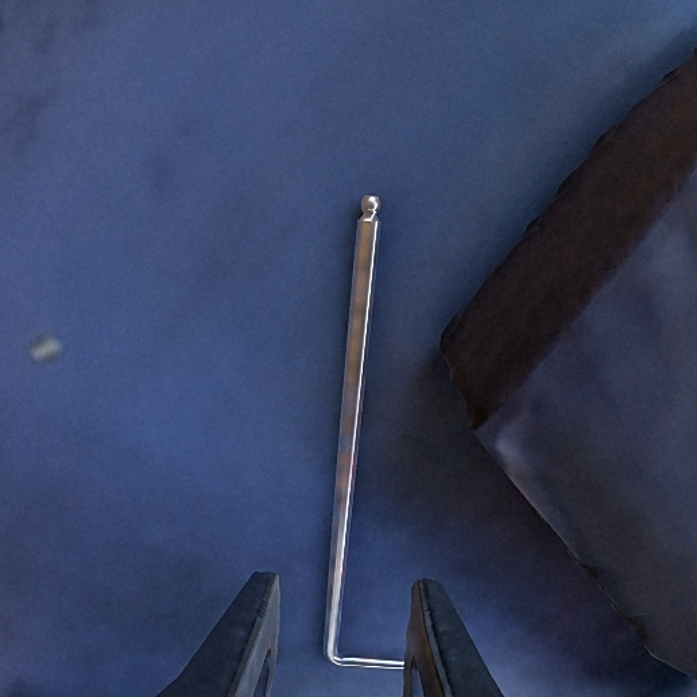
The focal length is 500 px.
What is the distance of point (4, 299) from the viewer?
10.5 centimetres

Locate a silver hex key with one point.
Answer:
(363, 302)

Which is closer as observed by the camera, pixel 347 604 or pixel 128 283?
pixel 128 283

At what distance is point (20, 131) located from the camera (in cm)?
9.1

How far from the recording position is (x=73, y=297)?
105 mm

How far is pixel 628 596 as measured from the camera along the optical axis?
0.257 ft

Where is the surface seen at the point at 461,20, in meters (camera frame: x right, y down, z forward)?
(0.022, -0.066, 0.083)

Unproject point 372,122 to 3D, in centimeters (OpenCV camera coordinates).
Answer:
(0.5, -4.5, 9.1)

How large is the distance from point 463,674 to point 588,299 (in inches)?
2.22

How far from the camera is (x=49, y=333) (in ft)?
0.35

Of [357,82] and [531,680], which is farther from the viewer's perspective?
[531,680]

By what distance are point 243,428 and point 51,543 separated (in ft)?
0.28

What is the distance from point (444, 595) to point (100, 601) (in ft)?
0.41

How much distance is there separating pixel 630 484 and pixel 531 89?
0.252ft

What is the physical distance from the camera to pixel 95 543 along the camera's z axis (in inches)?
5.15

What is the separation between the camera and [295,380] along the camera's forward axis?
0.11m

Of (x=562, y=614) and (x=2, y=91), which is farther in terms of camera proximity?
(x=562, y=614)

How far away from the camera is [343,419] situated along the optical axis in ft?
0.36
